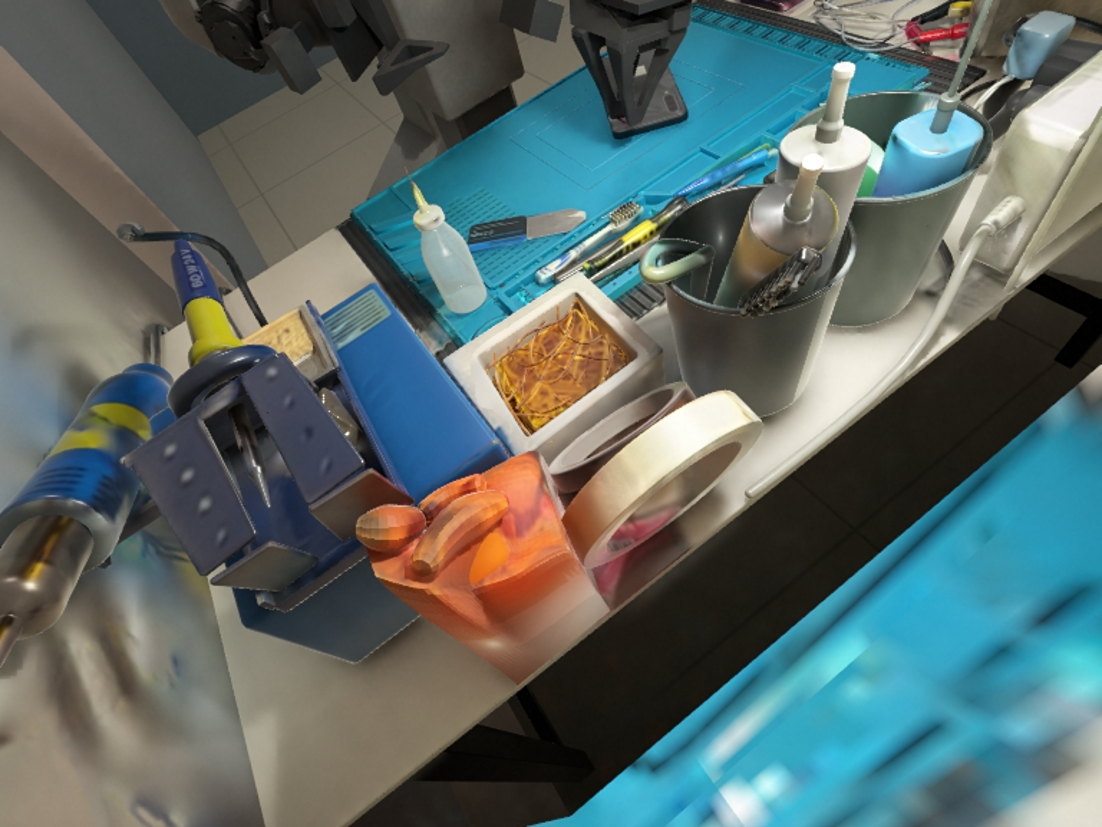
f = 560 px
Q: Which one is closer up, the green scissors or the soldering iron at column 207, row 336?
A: the soldering iron
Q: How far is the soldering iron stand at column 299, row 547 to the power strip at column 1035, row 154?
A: 17.3 inches
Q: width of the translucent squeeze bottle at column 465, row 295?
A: 1.4 inches
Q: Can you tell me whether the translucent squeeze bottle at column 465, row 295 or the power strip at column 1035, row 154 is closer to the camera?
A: the power strip
